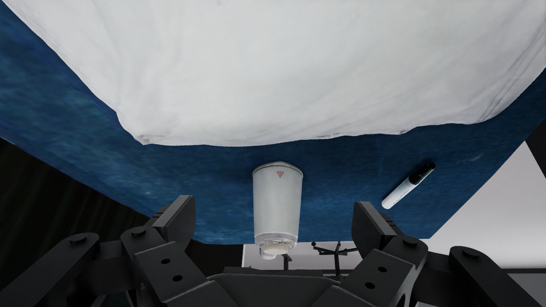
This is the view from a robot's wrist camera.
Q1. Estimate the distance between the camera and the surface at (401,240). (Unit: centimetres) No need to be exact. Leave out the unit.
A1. 10

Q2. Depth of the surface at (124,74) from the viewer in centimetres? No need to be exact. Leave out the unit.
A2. 24

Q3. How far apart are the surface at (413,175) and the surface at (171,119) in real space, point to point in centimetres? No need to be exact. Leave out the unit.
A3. 32

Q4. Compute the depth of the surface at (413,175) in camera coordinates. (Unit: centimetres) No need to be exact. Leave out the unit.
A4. 37

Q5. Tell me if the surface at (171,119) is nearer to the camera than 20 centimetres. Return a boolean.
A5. false

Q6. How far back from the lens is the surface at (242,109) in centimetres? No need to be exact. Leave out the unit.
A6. 27

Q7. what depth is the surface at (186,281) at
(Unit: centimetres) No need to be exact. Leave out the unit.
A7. 7

